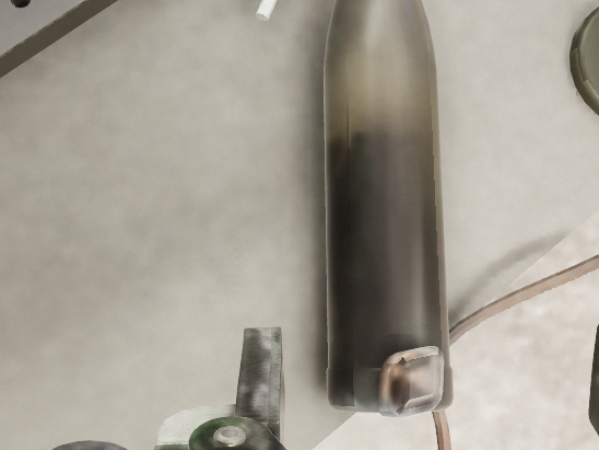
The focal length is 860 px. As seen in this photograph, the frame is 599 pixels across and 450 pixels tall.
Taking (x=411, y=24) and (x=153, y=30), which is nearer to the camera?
(x=411, y=24)

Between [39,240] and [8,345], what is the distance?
0.119 feet

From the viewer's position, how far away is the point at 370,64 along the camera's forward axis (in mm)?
278

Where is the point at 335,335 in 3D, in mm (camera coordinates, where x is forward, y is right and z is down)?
(275, 11, 35)

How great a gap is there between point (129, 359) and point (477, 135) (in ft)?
0.494

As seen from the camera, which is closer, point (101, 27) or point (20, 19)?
point (20, 19)

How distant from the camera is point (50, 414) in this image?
0.281 metres

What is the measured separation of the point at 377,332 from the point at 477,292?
6.4cm

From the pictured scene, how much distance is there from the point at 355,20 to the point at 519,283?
1.061 meters

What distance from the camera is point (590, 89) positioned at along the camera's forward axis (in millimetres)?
323

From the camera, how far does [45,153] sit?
29.3 centimetres

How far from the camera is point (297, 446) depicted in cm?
29.3

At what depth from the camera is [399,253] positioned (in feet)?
0.878

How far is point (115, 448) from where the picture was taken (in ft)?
0.385

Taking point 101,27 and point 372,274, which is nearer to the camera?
point 372,274

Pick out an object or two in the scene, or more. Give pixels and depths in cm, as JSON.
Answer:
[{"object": "dark cylinder", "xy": [400, 198], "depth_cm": 27.1}]

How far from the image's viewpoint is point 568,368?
1279mm

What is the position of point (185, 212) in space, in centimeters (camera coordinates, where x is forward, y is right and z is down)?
(29.9, -4.0, -0.4)
